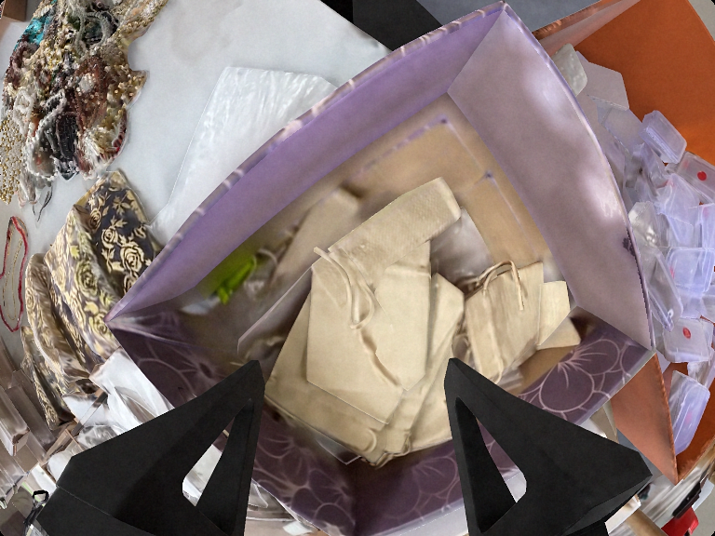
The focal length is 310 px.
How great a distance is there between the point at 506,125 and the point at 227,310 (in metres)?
0.227

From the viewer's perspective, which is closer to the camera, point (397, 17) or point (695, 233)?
point (695, 233)

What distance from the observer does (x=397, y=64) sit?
0.321 feet

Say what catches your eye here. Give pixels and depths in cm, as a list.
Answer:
- beige pouch (399, 351): 17.9 cm
- beige pouches (332, 428): 19.0 cm

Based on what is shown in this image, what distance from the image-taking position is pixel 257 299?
0.212 m

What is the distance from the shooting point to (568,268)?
7.50 inches

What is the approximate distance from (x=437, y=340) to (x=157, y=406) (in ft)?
0.615

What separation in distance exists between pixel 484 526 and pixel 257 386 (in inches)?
3.55

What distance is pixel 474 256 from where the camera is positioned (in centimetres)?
19.3

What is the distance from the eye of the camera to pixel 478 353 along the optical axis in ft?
0.641

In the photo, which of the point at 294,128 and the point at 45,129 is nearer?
the point at 294,128

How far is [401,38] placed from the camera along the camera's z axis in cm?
59.6

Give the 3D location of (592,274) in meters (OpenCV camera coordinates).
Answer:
(0.154, 0.004, 0.159)

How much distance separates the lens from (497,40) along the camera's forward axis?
0.105 metres

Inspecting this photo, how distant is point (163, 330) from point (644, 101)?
696 mm

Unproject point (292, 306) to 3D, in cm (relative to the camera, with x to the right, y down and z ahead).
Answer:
(-4.2, 2.5, 19.5)

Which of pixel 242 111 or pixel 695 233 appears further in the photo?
pixel 695 233

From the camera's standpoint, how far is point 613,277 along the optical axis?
13.6 cm
